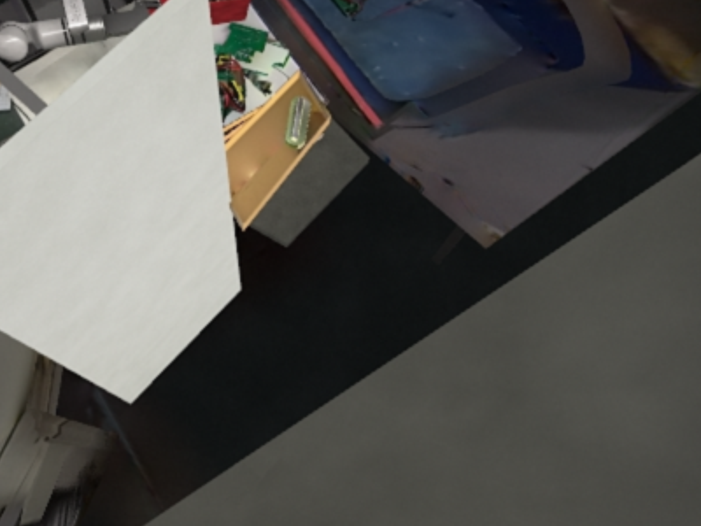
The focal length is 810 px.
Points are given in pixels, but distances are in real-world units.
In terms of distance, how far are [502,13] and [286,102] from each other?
0.67 m

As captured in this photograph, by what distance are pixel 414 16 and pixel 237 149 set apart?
0.61 m

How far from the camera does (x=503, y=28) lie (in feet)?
6.80

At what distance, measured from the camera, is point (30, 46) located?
2.40 m

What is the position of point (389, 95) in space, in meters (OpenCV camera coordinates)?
(0.098, -0.414, 2.005)

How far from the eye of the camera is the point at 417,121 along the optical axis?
2055mm

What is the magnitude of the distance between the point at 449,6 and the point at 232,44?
1.877ft

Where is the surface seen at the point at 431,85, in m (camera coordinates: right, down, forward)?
(0.203, -0.443, 2.020)

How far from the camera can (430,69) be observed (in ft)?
6.66

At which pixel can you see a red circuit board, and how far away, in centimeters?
(226, 6), 174.6 centimeters

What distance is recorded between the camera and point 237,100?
1.88 m

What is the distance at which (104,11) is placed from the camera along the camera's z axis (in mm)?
2222

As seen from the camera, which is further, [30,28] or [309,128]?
[309,128]

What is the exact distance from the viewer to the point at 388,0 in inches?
81.32

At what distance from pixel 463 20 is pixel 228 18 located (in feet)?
2.04

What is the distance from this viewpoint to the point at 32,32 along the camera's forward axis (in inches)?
65.51

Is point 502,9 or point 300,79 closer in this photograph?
point 300,79

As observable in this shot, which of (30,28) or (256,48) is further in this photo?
(256,48)
